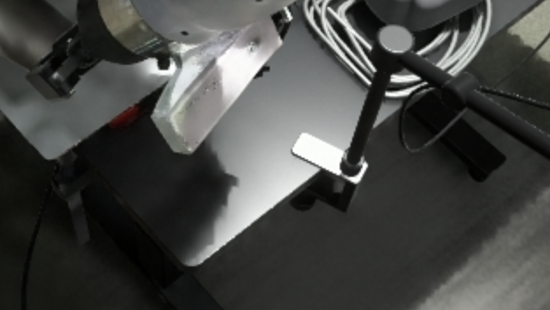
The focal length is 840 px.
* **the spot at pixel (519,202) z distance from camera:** 1.91 m
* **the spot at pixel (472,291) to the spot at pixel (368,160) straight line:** 0.38 m
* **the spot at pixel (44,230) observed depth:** 1.76 m
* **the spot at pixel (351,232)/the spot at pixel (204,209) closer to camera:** the spot at pixel (204,209)
